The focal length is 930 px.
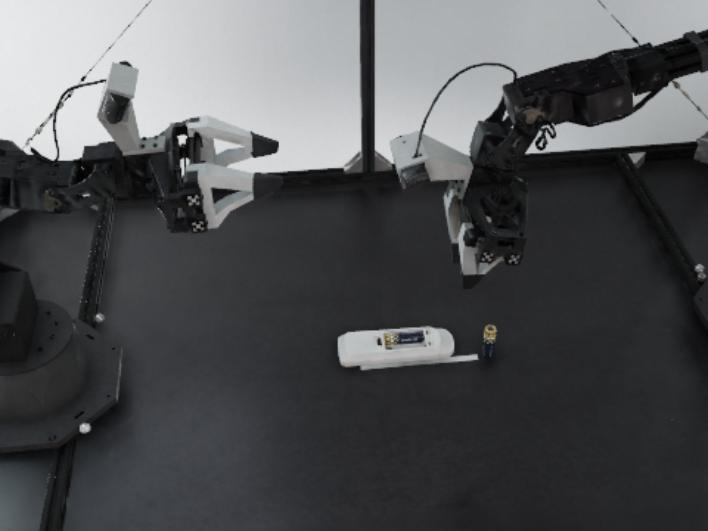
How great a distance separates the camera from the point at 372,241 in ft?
4.491

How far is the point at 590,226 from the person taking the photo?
1389mm

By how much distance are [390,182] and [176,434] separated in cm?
57.8

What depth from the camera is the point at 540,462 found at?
1055 millimetres

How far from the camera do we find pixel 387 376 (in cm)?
115.9

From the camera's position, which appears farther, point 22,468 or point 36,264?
point 36,264

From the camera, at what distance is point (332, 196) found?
4.777 feet

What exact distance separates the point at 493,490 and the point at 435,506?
68mm

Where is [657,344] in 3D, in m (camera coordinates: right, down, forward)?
(0.387, 0.101, 1.197)

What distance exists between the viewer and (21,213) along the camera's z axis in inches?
56.49

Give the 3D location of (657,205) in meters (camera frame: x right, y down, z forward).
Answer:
(0.449, -0.089, 1.391)

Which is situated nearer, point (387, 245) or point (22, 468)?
point (22, 468)

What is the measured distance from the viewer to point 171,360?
1.186 meters

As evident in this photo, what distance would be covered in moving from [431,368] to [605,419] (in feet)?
0.711

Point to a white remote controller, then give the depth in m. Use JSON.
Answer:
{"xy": [356, 350], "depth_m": 1.168}

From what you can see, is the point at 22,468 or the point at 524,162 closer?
the point at 22,468

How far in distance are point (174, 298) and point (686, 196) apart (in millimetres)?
789

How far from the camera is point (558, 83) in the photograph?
92.5cm
